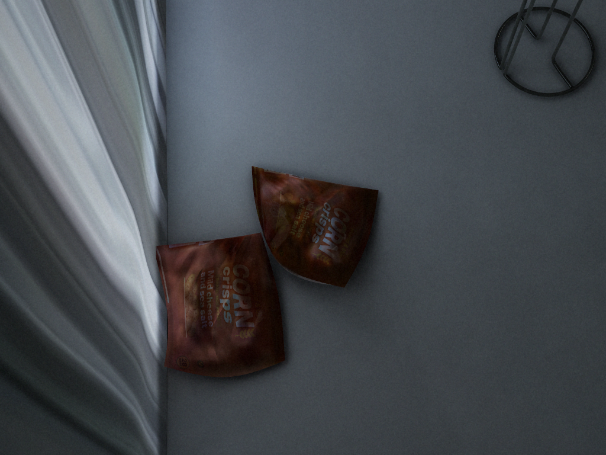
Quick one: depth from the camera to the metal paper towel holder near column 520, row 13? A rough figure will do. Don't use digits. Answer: four feet
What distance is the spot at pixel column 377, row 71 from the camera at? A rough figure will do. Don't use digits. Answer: four feet
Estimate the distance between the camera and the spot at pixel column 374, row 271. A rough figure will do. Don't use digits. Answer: four feet
